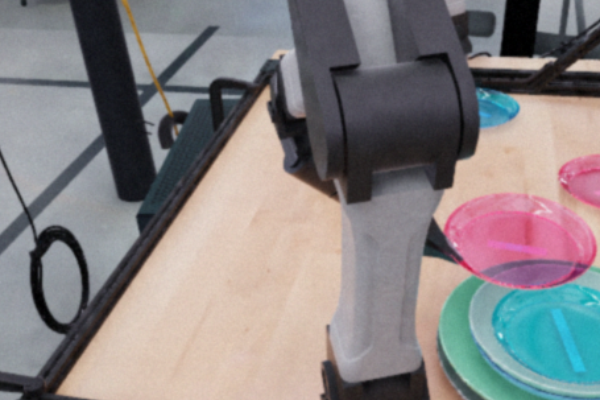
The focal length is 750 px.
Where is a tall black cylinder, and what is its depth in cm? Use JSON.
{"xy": [99, 50], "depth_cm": 239.3}
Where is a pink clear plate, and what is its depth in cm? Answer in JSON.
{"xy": [557, 248], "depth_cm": 79.2}
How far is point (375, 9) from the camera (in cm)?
47.8
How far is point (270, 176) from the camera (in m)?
1.17
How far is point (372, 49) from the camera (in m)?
0.48
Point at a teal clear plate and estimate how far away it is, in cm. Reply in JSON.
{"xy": [563, 337], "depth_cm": 78.6}
